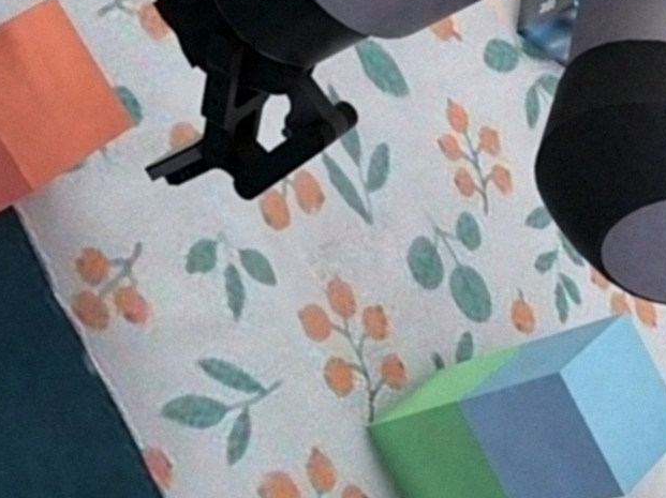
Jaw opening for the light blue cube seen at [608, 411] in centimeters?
Approximately 9.8 cm.
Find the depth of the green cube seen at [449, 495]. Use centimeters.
The camera is 92.9 cm from the green cube seen at [449, 495].
